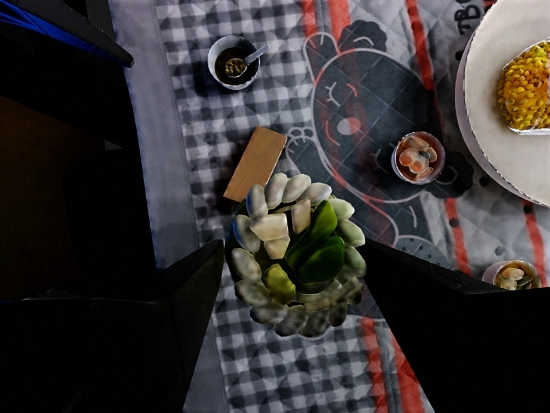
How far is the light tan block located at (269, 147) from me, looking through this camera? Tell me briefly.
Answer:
It's roughly 183 mm from the lens.
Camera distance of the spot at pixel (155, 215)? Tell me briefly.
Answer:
194 mm or so.
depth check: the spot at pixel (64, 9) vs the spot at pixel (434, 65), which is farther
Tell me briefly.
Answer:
The spot at pixel (434, 65) is the farther one.
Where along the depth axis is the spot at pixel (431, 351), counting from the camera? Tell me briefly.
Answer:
Around 68 mm.
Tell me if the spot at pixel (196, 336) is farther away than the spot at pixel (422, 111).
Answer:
nope
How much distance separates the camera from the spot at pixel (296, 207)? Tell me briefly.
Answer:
84 mm.
